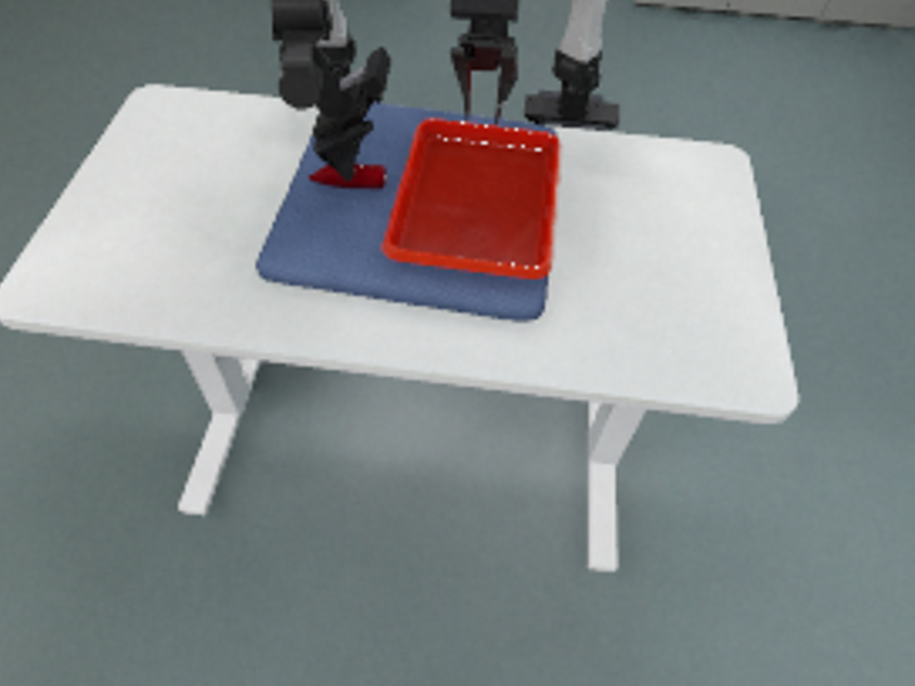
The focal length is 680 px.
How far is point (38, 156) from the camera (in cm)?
233.2
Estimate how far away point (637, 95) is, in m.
2.636
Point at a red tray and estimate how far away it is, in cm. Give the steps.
Position in the image: (435, 213)
Edges: (397, 186), (557, 208)
Apparent size = √((557 − 397)² + (208 − 186)²) = 162 px
Physical size ≈ 26.2 cm
Depth = focal length × physical size / apparent size = 680 × 26.2 / 162 = 110.0 cm
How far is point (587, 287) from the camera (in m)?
1.071
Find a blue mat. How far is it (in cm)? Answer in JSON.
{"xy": [321, 243], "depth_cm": 106.3}
